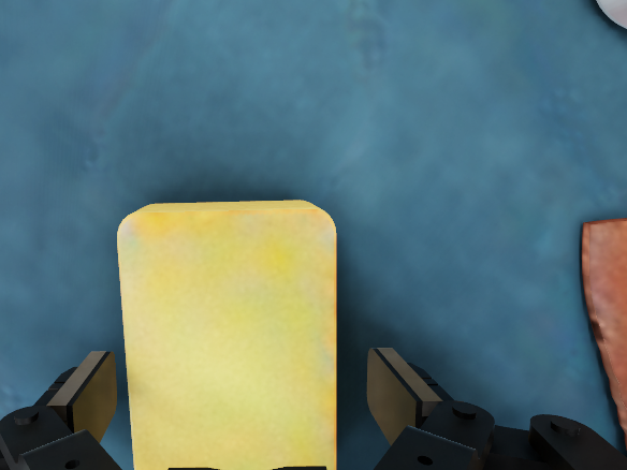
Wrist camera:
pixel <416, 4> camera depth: 6 inches
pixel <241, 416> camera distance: 5 inches
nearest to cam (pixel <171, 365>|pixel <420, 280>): Pixel <171, 365>
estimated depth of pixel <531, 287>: 7 inches
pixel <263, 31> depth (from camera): 6 inches
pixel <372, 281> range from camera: 7 inches
